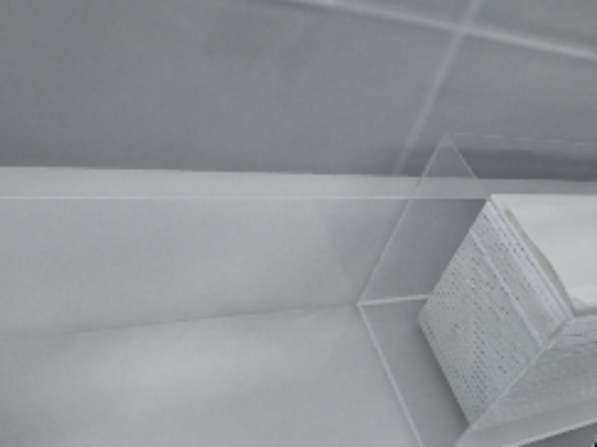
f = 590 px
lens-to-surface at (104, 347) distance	35.5 centimetres.
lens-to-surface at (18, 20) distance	24.9 centimetres.
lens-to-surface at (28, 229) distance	29.5 centimetres.
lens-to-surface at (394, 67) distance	30.7 centimetres.
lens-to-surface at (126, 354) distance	35.4 centimetres.
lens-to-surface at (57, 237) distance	30.3 centimetres.
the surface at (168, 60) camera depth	27.5 centimetres.
